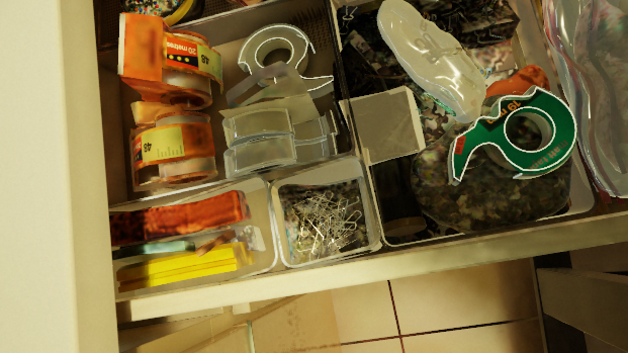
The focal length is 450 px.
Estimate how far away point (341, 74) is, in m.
0.37
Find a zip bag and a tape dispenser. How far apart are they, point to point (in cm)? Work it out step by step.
Zip bag: pixel (593, 32), depth ≈ 31.2 cm
Tape dispenser: pixel (494, 139), depth ≈ 31.0 cm
Gap across the image ≈ 10.1 cm
Depth gap = 31.2 − 31.0 = 0.2 cm
Distance = √(gap across the image² + depth gap²) = √(10.1² + 0.2²) = 10.1 cm
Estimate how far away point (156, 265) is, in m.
0.36
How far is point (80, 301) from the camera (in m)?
0.21
